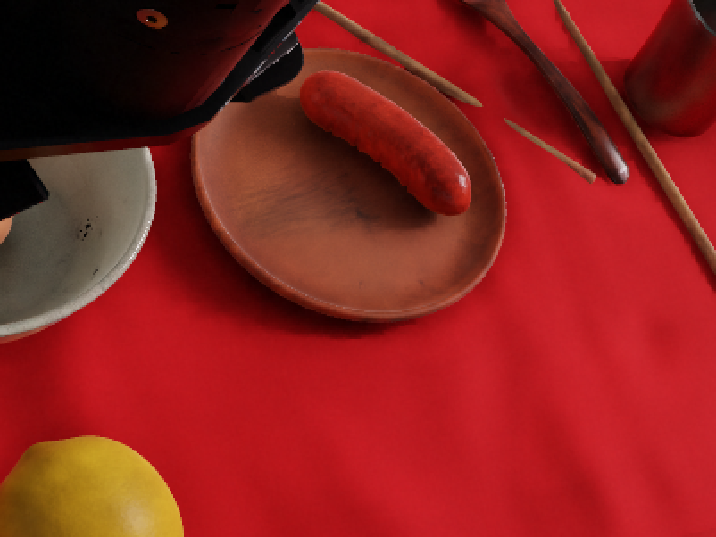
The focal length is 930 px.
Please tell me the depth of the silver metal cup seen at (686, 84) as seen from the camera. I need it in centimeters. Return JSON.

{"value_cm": 49.7}

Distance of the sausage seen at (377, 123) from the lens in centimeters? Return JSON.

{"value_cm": 42.9}

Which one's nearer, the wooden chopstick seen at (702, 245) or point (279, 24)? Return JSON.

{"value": "point (279, 24)"}

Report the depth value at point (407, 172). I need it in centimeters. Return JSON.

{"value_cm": 42.8}

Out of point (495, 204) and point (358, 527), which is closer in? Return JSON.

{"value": "point (358, 527)"}

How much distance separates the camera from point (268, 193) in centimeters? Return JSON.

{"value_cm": 42.0}

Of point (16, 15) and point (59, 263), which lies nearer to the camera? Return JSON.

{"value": "point (16, 15)"}

